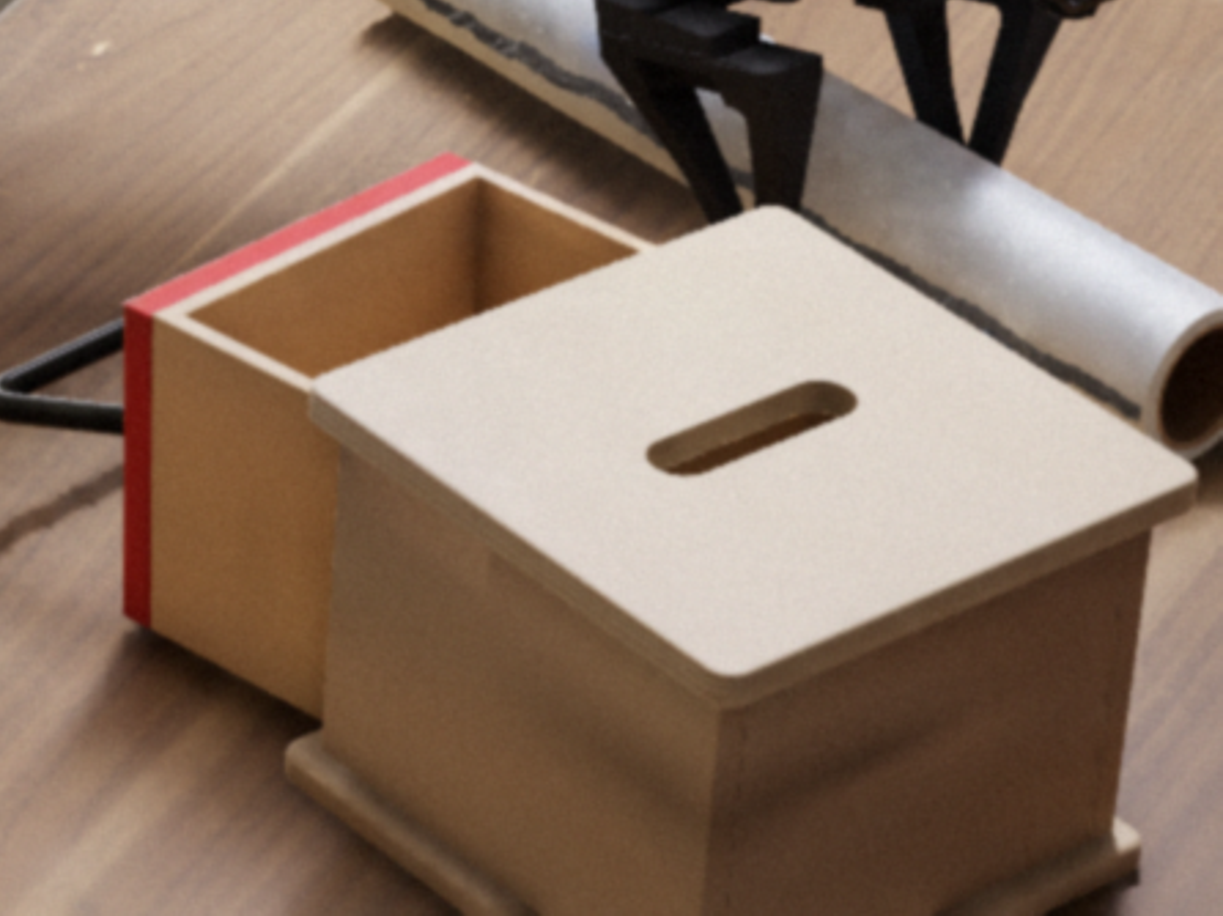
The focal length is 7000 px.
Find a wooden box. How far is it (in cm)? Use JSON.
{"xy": [516, 678], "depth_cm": 160.4}
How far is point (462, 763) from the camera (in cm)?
163.2
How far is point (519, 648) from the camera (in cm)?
159.9
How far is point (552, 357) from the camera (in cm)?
164.0
